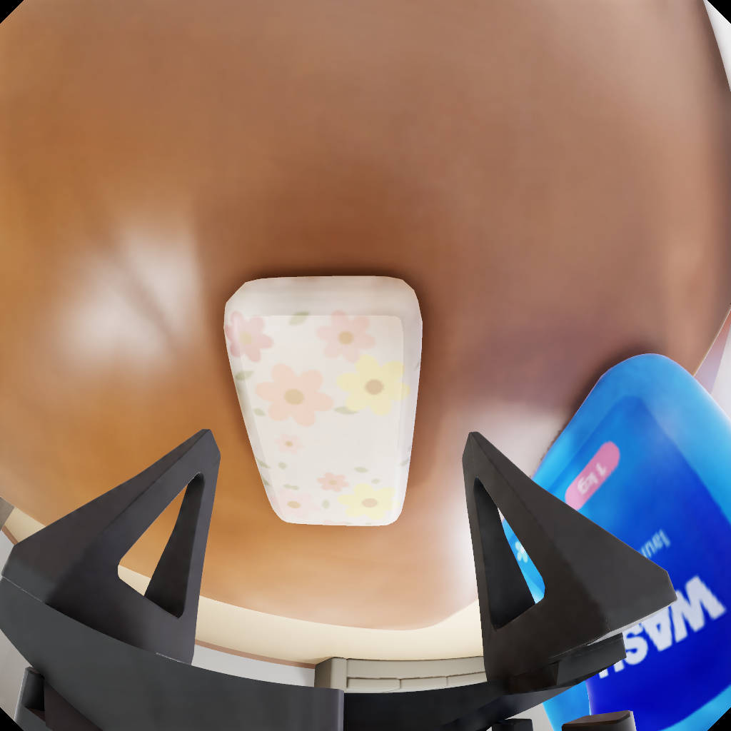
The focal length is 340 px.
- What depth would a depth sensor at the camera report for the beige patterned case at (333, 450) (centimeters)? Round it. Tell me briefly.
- Approximately 11 centimeters.
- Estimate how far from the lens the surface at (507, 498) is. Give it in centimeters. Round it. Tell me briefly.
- Close to 7 centimeters.
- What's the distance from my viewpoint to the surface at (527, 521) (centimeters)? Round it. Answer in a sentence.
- It's 6 centimeters away.
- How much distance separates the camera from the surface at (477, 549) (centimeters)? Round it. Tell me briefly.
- About 9 centimeters.
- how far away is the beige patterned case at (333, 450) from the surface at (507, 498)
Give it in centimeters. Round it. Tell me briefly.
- Around 6 centimeters.
